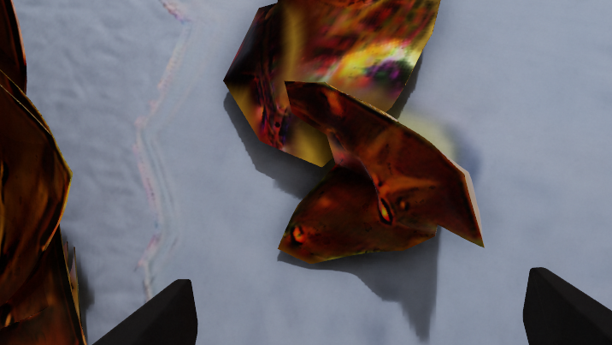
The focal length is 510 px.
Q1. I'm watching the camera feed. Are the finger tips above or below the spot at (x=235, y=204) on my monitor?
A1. Below

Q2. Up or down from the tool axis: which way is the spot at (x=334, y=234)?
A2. Down

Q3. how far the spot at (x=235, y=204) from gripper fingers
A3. About 4.5 inches

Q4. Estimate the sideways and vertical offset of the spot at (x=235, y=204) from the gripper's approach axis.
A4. 1.9 inches left / 1.7 inches down

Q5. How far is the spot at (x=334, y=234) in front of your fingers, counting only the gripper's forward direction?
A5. About 2.9 inches

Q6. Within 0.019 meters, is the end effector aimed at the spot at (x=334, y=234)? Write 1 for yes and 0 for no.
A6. 0

